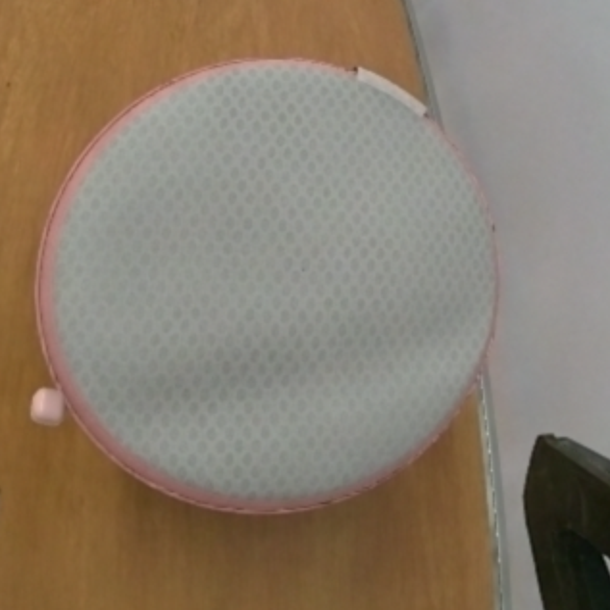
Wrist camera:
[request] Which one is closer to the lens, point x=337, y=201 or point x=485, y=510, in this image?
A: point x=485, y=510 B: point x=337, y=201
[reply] B
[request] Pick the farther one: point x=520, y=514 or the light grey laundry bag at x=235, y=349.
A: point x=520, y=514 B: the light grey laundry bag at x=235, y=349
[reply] A
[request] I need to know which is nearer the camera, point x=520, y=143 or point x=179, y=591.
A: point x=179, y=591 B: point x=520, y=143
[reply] A
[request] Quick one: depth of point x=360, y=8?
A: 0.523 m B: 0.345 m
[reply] A
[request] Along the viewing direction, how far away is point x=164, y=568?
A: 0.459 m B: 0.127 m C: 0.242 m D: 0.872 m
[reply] C
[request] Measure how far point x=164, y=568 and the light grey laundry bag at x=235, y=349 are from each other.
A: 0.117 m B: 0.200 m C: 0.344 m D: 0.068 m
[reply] A
